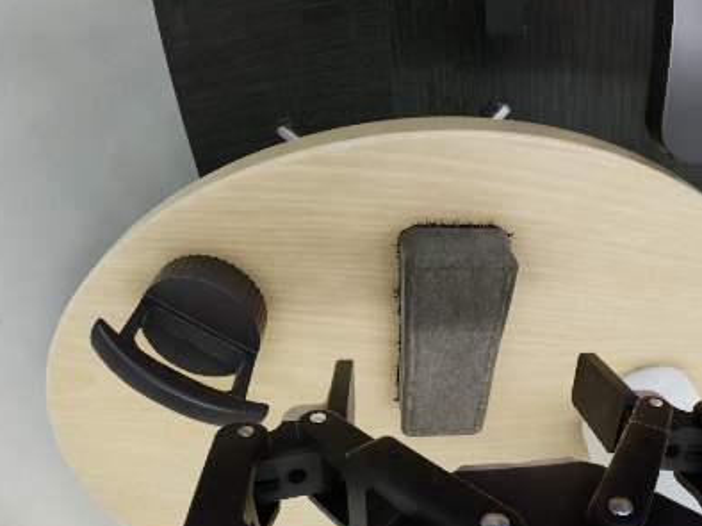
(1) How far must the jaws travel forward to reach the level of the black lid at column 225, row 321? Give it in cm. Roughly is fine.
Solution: 4 cm.
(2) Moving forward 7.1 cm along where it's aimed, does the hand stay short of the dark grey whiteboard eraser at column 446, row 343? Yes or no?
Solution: No.
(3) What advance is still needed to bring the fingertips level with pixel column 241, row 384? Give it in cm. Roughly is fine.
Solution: 3 cm.
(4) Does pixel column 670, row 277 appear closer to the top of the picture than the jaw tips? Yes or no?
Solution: Yes.
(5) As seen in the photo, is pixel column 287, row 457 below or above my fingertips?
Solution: Below.
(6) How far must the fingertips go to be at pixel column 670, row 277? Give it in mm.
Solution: 148 mm.
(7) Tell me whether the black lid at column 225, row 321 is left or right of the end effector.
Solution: Left.
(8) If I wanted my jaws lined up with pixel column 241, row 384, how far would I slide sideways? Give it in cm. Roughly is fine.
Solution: Left: 10 cm.
